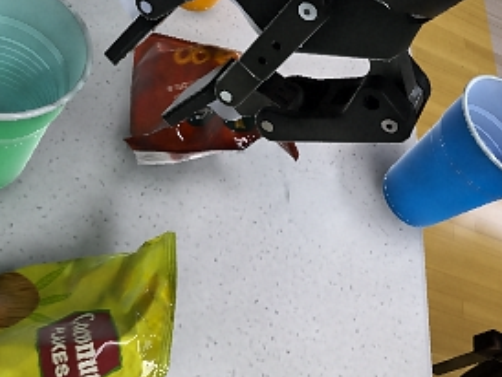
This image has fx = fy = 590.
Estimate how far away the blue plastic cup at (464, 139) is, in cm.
43.0
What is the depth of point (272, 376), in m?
0.380
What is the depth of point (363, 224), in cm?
47.5
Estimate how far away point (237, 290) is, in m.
0.401
